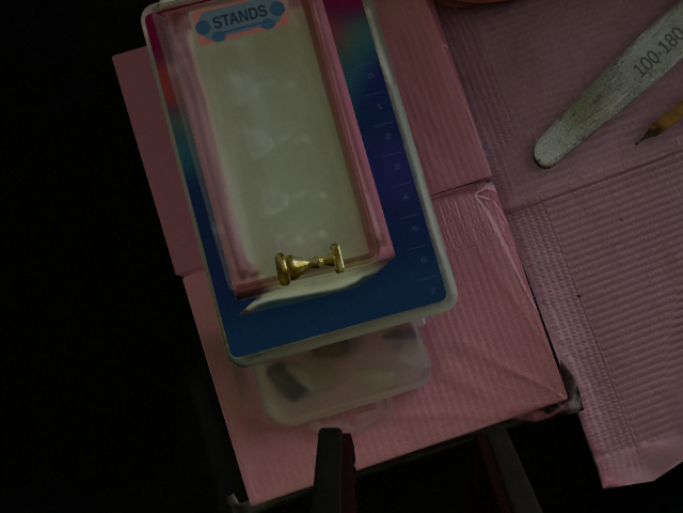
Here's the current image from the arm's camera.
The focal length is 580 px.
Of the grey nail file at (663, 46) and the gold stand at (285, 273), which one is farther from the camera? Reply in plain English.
From the camera's viewpoint, the farther of the gold stand at (285, 273) and the grey nail file at (663, 46) is the grey nail file.
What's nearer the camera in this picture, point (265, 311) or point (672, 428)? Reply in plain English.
Between point (265, 311) and point (672, 428), the one that comes first in depth is point (265, 311).
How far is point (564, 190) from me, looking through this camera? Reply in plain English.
The range from the camera to point (564, 190) is 31.4cm.
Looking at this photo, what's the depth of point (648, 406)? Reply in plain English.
Point (648, 406) is at a depth of 30.5cm.
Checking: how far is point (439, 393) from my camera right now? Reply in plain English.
As far as I can tell, point (439, 393) is 28.6cm from the camera.
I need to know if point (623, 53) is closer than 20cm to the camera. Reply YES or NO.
NO
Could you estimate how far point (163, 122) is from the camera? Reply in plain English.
The scene depth at point (163, 122) is 29.4cm.
